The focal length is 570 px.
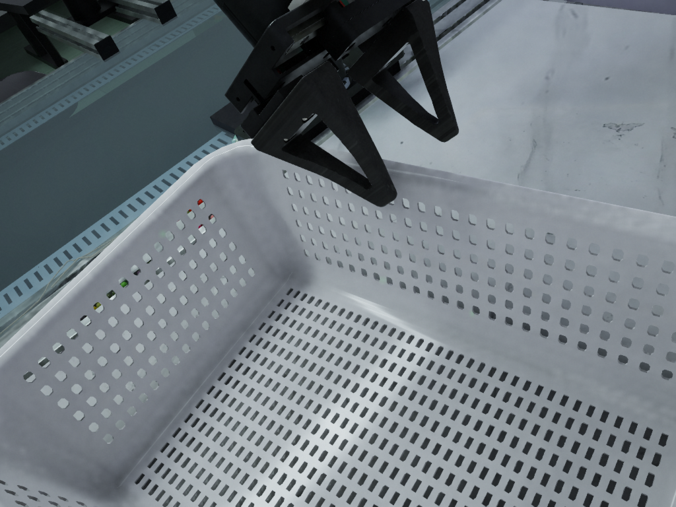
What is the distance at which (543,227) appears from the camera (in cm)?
28.0

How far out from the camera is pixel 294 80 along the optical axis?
0.276 m

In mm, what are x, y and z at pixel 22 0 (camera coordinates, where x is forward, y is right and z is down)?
(1541, -860, -691)

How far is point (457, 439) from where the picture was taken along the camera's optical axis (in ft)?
1.055

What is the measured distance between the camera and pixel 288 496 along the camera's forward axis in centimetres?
32.2

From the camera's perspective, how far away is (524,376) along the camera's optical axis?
33.0cm

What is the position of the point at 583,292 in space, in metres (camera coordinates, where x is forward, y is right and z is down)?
(0.289, 0.126, 0.020)

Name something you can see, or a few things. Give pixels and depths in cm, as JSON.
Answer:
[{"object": "white plastic basket", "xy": [109, 475], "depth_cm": 35.8}]

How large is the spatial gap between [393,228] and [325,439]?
13.4 centimetres

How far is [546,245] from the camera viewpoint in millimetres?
285

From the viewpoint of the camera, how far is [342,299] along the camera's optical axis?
0.409 metres

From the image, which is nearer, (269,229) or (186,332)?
(186,332)

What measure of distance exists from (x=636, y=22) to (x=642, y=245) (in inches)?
15.79

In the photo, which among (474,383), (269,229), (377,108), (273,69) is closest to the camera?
(273,69)

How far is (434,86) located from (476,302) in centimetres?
13.0

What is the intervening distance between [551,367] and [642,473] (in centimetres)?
6.9

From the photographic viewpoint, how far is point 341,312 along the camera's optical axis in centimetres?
40.8

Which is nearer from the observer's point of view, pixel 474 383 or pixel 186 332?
pixel 474 383
